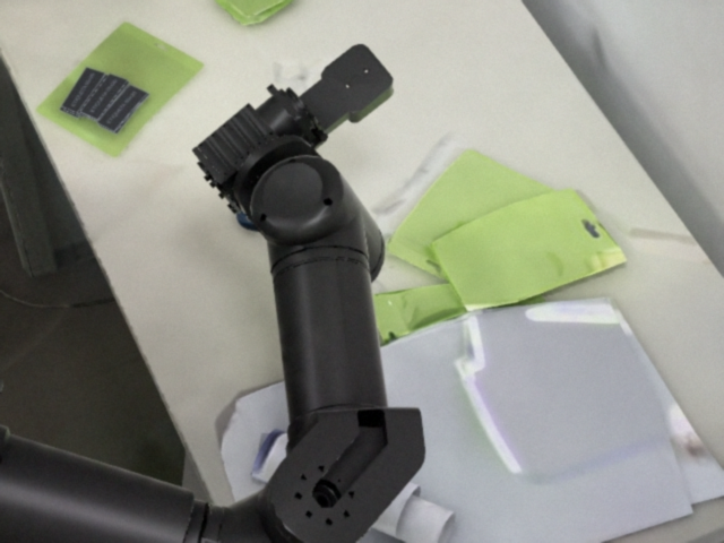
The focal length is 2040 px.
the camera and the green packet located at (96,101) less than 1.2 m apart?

no

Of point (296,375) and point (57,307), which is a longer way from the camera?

point (57,307)

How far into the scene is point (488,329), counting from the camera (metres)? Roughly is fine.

1.9

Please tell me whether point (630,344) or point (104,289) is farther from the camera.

point (104,289)

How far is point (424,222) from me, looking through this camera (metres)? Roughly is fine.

2.0

